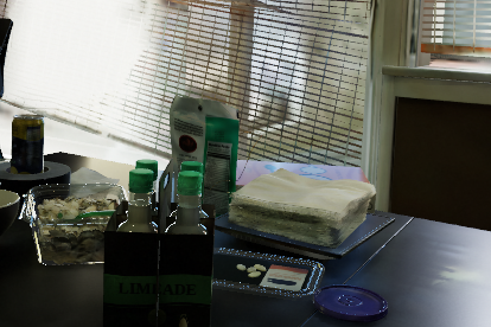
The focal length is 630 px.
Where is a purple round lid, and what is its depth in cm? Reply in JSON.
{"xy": [349, 305], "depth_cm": 73.1}
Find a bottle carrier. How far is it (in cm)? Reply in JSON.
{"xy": [167, 277], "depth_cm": 63.9}
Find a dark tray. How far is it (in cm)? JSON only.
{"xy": [298, 249], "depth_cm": 84.0}
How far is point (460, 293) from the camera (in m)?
0.802
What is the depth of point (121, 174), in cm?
134.7
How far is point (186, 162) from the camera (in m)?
0.712
